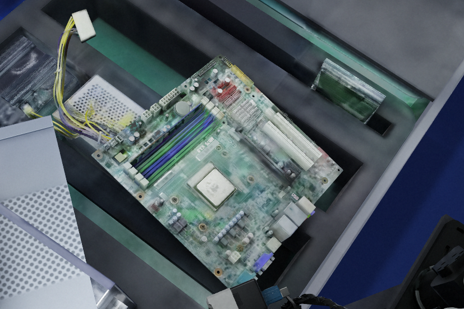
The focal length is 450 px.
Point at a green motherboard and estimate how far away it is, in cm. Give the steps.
Location: (252, 161)
Edge pixels: (155, 102), (292, 234)
Size in the image = sqrt((292 - 155)^2 + (234 - 102)^2) = 190 px
Actual size: about 24.2 cm
Depth = focal length * actual size / size in the image = 450 * 24.2 / 190 = 57.3 cm
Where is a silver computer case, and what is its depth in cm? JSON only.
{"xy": [112, 303], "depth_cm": 42.5}
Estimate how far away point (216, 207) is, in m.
0.566
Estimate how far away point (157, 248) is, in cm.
58.1
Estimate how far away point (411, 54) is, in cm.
69.7
